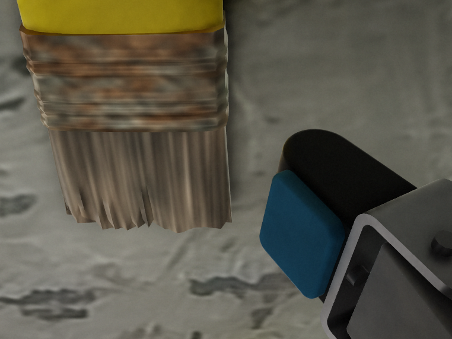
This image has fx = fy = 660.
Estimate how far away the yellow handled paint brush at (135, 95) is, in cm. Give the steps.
Real span ~ 5.2 cm
Edge pixels: (36, 98), (228, 93)
Span in the image = sqrt((228 - 36)**2 + (98 - 93)**2) = 192 px
Depth = focal length * real span / span in the image = 660 * 5.2 / 192 = 17.9 cm
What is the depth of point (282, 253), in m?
0.133
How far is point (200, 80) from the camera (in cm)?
17.1
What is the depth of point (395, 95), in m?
0.184
